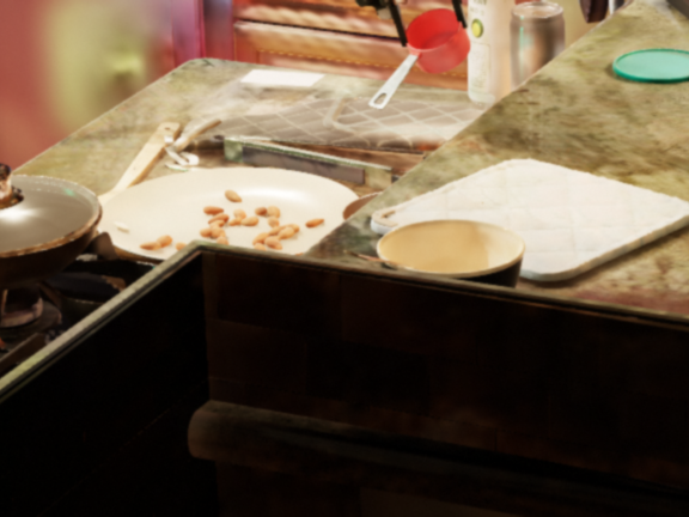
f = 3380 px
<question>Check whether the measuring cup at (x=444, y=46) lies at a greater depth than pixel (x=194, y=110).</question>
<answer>no</answer>
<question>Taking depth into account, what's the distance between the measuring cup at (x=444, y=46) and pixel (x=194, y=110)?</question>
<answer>0.69 m</answer>
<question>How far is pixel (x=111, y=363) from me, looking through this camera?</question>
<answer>2.34 m</answer>
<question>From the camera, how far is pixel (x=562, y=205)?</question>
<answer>2.81 m</answer>
